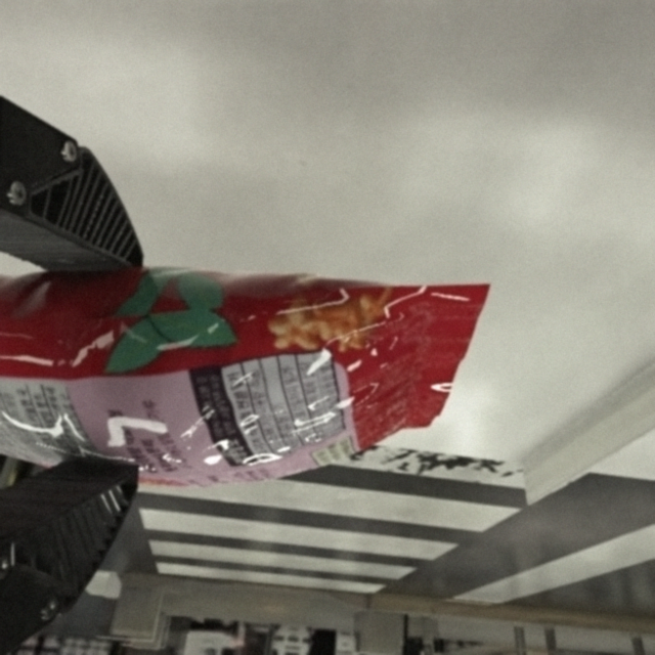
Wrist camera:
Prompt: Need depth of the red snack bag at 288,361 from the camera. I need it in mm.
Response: 147

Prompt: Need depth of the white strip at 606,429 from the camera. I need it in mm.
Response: 535

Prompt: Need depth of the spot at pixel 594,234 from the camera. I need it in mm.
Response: 352

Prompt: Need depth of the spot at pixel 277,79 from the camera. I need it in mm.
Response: 275

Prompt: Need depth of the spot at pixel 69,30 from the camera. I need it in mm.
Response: 260

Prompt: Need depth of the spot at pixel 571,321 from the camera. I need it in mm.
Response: 430

